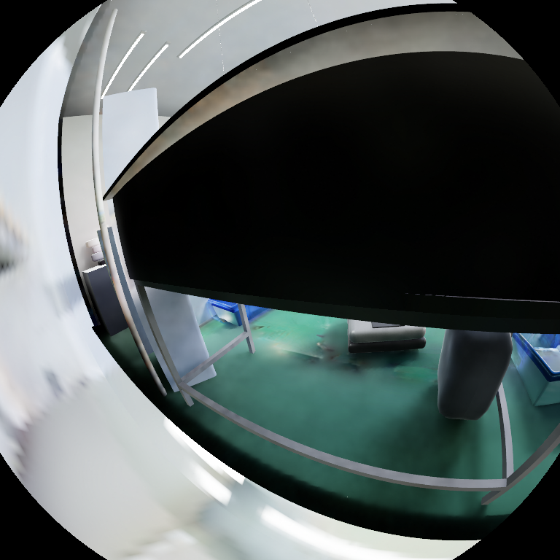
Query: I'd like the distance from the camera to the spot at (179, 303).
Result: 1100 mm
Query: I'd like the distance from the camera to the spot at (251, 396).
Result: 1100 mm
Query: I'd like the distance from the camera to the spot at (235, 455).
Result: 748 mm
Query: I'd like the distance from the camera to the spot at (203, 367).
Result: 1134 mm
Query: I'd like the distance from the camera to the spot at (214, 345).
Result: 1634 mm
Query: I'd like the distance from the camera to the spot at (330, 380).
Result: 1130 mm
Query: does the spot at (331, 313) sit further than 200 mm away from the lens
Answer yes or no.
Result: yes
